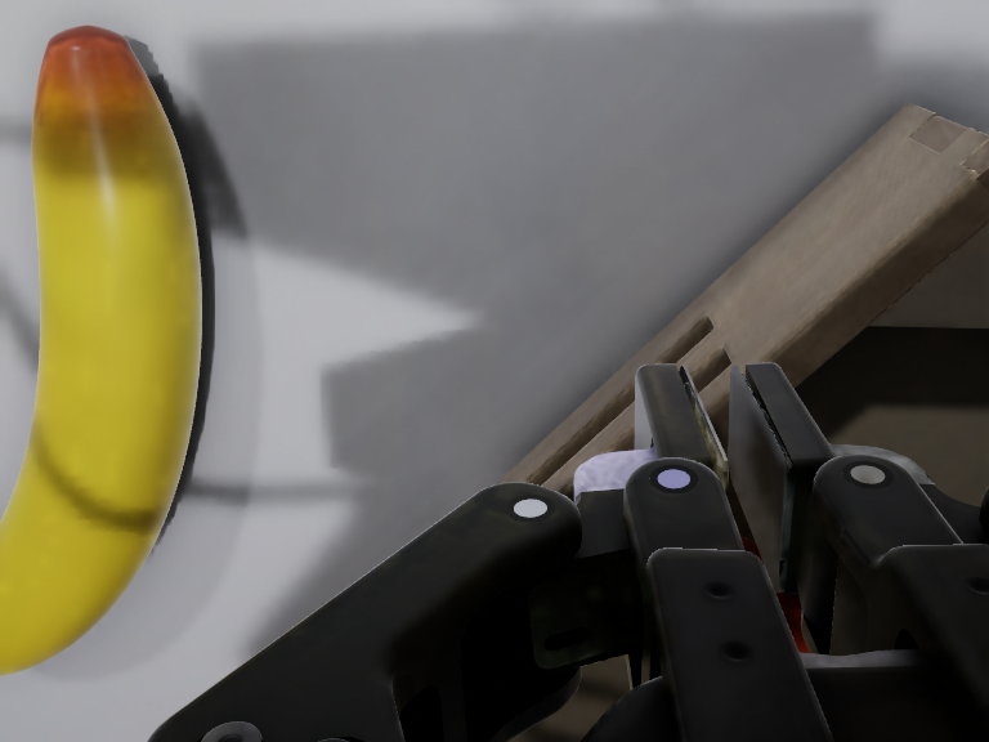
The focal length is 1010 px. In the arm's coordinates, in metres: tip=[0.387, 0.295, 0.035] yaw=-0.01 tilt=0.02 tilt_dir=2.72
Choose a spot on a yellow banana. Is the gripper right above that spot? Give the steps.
Yellow banana: pixel (129, 156)
Spot straight below the gripper: (651, 275)
Gap right in the image ≈ -0.109 m
Gap up in the image ≈ 0.037 m
Image right, in the arm's axes = (cos(yaw), sin(yaw)) = (cos(-0.01), sin(-0.01)) = (1.000, -0.010)
Image up, in the arm's axes = (-sin(yaw), cos(yaw)) = (0.010, 1.000)
Move = gap right · image right + gap up · image up = -0.109 · (1.000, -0.010) + 0.037 · (0.010, 1.000) = (-0.109, 0.038) m
New position = tip + move = (0.387, 0.295) + (-0.109, 0.038) = (0.278, 0.333) m
Length of the move = √((-0.109)² + 0.038²) = 0.115 m
Lined up (within 0.02 m)? 0.115 ≥ 0.02, so no
